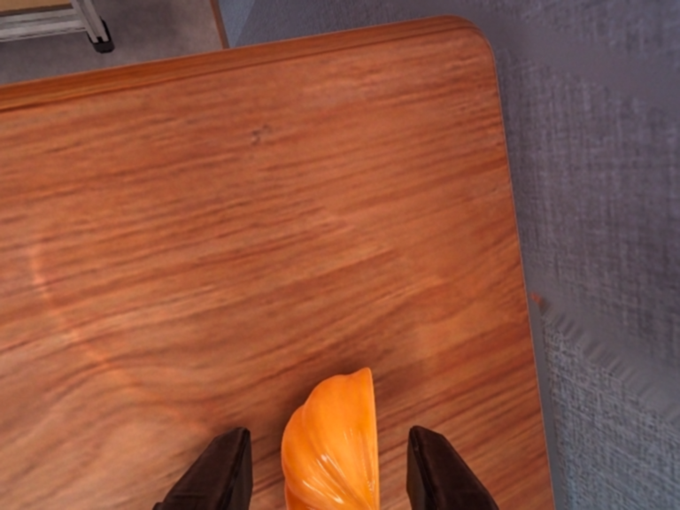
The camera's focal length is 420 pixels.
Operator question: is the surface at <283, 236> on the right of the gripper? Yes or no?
No.
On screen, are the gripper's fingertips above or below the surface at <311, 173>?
In the image, the gripper's fingertips are below the surface at <311, 173>.
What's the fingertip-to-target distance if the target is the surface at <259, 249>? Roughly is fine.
8 centimetres.
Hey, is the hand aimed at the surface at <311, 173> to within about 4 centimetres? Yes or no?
No.
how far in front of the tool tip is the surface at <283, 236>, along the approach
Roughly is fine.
1 centimetre.
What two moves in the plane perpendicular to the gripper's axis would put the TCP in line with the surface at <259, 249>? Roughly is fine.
The gripper should go 2 centimetres to the left and 7 centimetres up.
